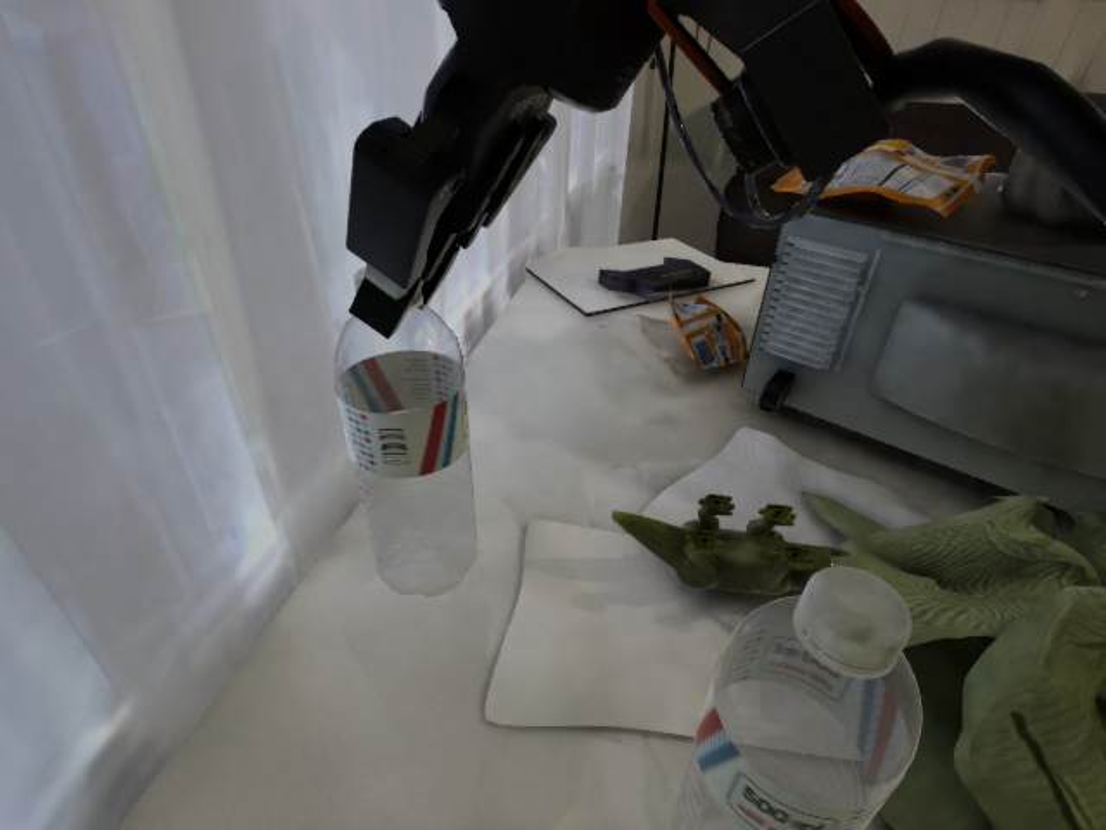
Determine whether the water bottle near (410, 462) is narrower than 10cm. Yes
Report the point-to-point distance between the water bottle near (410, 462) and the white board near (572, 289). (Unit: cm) 57.4cm
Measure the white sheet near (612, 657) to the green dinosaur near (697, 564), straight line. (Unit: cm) 8.1cm
